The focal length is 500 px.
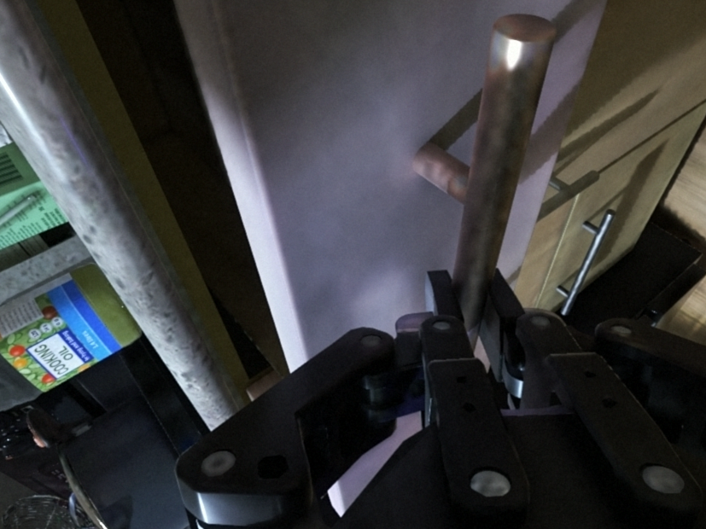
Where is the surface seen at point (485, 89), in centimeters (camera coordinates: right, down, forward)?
(2.8, -3.6, 10.6)

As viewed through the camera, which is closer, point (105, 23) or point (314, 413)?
point (314, 413)

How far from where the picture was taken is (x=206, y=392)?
11.34 inches

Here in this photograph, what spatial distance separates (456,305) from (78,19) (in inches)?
6.85

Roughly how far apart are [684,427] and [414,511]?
0.072m

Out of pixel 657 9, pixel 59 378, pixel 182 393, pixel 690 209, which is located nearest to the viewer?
pixel 657 9

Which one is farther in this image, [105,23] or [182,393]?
[182,393]

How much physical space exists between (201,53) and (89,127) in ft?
0.302

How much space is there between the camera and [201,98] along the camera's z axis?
17.96 inches

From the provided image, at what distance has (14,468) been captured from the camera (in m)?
0.912

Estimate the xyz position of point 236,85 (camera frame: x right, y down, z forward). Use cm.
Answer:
(-2.1, -3.2, 9.4)

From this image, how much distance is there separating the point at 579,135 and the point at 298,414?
0.468 metres

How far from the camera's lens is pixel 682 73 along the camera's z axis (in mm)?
550

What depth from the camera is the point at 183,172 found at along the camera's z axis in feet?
1.788

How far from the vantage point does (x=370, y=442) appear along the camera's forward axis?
122 millimetres

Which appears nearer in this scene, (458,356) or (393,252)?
(458,356)

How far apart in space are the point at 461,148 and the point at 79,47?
15.3 cm

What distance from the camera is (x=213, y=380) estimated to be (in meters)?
0.285

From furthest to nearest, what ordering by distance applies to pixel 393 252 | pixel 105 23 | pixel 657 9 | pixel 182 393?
pixel 182 393
pixel 105 23
pixel 657 9
pixel 393 252

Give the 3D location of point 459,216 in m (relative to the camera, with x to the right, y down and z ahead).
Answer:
(0.037, -0.016, 0.174)

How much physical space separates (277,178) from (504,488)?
7.7 cm

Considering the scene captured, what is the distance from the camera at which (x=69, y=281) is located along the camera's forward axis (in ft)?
1.937

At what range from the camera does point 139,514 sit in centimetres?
69.9
